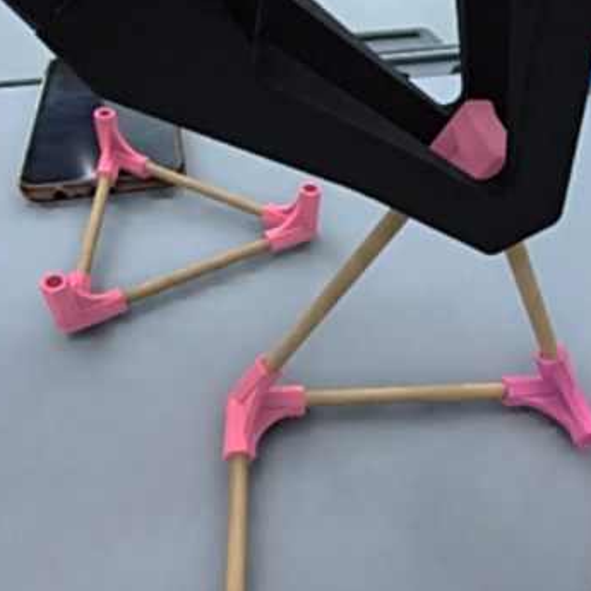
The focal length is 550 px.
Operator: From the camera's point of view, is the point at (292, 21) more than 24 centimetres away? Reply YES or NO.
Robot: NO.
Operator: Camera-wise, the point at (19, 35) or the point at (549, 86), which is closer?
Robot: point at (549, 86)
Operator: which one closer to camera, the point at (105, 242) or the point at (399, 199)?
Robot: point at (399, 199)
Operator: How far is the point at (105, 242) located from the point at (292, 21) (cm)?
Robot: 16.2
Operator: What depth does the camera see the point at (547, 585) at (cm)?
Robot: 12.9
